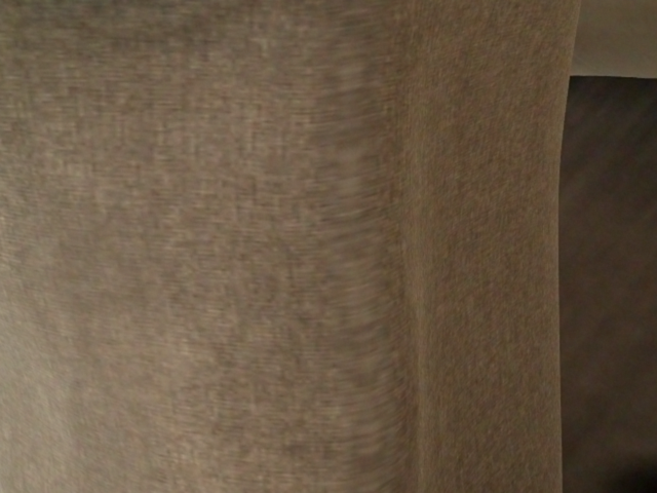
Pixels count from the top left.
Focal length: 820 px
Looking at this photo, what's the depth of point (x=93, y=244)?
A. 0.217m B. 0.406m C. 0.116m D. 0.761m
C. 0.116m
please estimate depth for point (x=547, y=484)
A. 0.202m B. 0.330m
A. 0.202m
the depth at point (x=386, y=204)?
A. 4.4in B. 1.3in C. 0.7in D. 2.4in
A. 4.4in
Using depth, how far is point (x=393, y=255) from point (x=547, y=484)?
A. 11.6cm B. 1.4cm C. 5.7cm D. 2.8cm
A. 11.6cm
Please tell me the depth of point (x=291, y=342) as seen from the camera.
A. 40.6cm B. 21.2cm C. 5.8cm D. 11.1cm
D. 11.1cm
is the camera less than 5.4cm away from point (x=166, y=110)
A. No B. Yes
A. No
